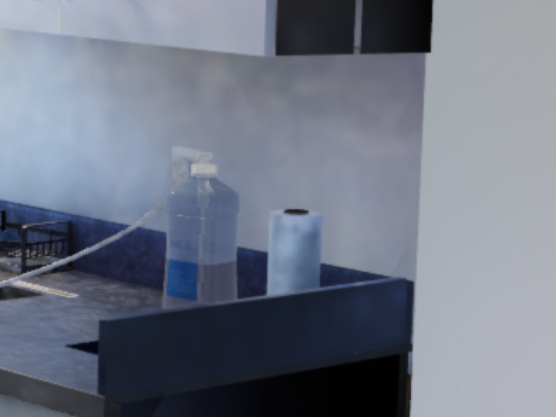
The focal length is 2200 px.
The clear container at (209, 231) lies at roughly 11.7 feet from the camera.
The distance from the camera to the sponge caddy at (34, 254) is 13.0 feet.
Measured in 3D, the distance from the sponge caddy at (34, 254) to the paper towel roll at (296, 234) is 2.5 feet.
